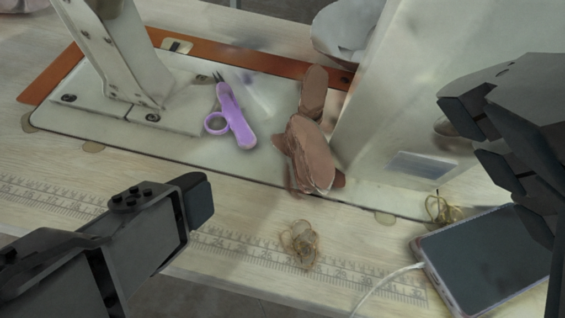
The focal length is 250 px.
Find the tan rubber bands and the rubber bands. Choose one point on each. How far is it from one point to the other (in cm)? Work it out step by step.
Tan rubber bands: pixel (301, 254), depth ≈ 24.8 cm
Rubber bands: pixel (449, 213), depth ≈ 28.1 cm
Gap across the image ≈ 17.0 cm
Depth gap = 28.1 − 24.8 = 3.3 cm
Distance = √(gap across the image² + depth gap²) = √(17.0² + 3.3²) = 17.3 cm
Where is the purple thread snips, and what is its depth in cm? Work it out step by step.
Pixel: (227, 94)
Opposite edges: (204, 124), (238, 106)
Apparent size = √((238 − 204)² + (124 − 106)²) = 38 px
True size ≈ 5.0 cm
Distance from the camera = focal length × true size / apparent size = 250 × 5.0 / 38 = 32.9 cm
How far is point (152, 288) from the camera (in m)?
0.901
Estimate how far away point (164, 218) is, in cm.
11.2
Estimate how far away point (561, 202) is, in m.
0.077
